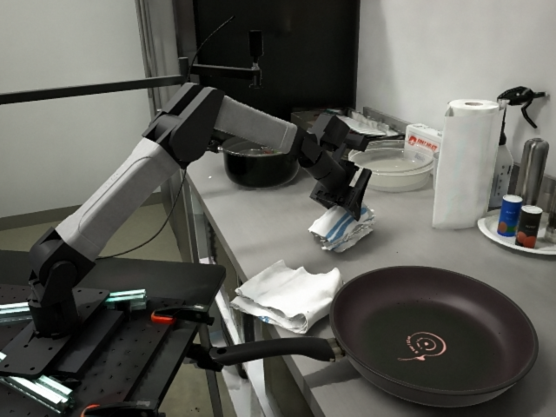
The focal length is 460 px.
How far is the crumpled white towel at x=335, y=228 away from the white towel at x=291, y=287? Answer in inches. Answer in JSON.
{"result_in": 8.1}
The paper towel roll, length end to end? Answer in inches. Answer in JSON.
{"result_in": 12.6}
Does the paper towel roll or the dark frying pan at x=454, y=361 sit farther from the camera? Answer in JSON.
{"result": "paper towel roll"}
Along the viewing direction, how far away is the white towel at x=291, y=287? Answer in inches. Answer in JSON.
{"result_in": 35.2}
